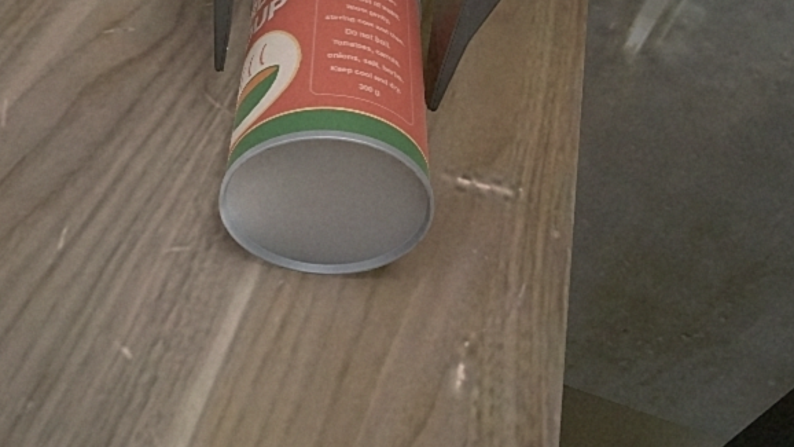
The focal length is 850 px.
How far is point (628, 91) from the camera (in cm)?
94.7
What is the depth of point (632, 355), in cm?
123.7
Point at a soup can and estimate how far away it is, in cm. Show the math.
Pixel: (320, 63)
Opposite edges: (236, 107), (425, 107)
Size in pixels = 425 - 236 = 189 px
Actual size ~ 6.2 cm
Depth = focal length * actual size / size in pixels = 850 * 6.2 / 189 = 27.9 cm
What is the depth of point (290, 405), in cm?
25.6
